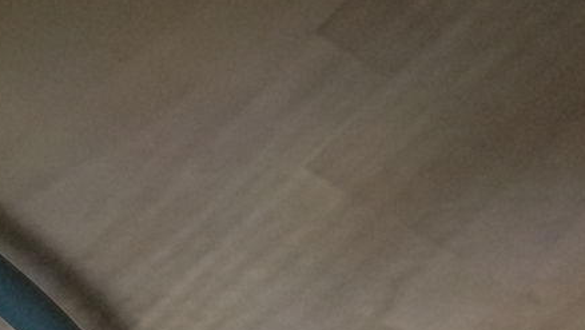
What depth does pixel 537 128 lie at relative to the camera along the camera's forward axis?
0.550ft

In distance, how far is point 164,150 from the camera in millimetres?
180

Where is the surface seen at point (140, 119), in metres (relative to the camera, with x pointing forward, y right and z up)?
(0.176, -0.025, 0.008)

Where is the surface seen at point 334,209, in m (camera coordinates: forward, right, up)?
(0.186, 0.008, -0.008)

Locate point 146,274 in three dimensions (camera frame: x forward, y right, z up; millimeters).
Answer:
(204, -28, -21)

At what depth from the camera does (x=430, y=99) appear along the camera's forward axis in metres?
0.166

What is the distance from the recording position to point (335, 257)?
195mm

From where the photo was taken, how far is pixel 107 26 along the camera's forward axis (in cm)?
16.2

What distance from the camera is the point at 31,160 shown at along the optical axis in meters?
0.185

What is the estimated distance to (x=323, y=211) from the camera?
7.36 inches

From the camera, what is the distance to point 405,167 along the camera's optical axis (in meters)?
0.177

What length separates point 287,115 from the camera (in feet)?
0.563
